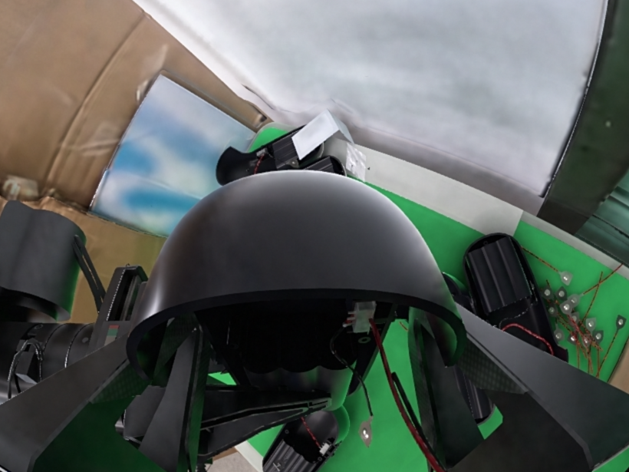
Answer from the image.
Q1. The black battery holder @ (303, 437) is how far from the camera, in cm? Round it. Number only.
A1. 28

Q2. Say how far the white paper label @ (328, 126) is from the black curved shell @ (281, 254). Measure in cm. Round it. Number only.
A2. 32

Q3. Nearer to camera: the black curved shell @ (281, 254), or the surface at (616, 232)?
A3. black curved shell @ (281, 254)

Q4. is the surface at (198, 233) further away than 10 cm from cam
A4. no

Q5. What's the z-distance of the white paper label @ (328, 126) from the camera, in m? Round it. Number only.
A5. 0.33

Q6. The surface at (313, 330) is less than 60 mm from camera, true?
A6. no

